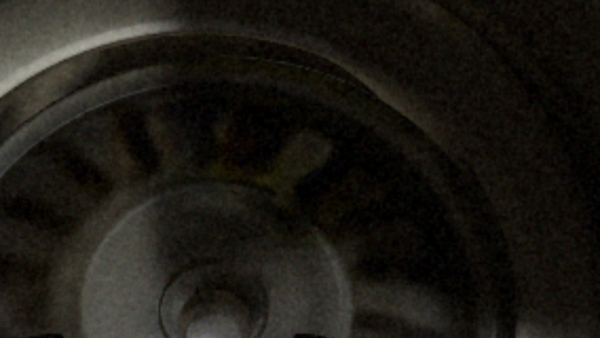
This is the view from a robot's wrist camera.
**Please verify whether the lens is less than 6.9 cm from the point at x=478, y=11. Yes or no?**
no

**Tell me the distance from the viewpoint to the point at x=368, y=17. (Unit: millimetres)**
104 mm

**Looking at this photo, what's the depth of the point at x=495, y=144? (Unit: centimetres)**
11 cm

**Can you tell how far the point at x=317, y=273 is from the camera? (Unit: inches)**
5 in

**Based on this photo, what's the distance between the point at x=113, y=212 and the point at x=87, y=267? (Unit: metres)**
0.01 m

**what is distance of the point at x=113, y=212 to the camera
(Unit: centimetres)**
12 cm

